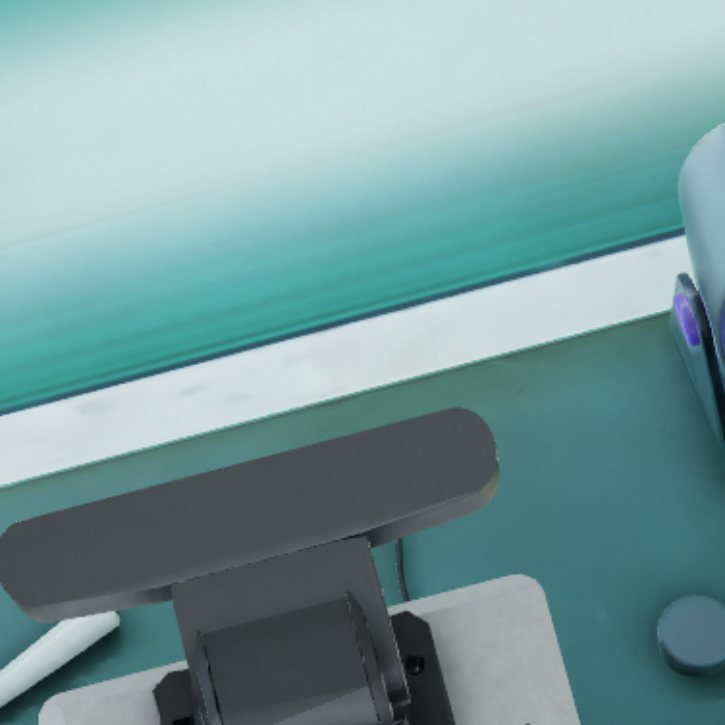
<question>Tell me how far it is between pixel x=0, y=114 and the round disk at x=700, y=652. (in metres) Roughly is fine. Number only.</question>
<answer>0.5</answer>
<question>What distance is pixel x=249, y=253 from the camera at, in metres? Roughly is fine. Number only.</question>
<answer>2.7</answer>
<question>What's the range from the camera to the round disk at x=700, y=652, in metres? Roughly is fine. Number only.</question>
<answer>2.6</answer>
<question>What's the range from the camera to pixel x=187, y=284, in metres? Roughly is fine. Number only.</question>
<answer>2.7</answer>
<question>Tell me the distance from the viewpoint to pixel x=51, y=405. (in metres) Roughly is fine. Number only.</question>
<answer>2.7</answer>
<question>Is pixel x=0, y=114 less than 6 metres away from where the picture was taken?</question>
<answer>Yes</answer>
<question>For this image, determine the depth of pixel x=349, y=467. (in metres) Roughly is fine. Number only.</question>
<answer>1.8</answer>
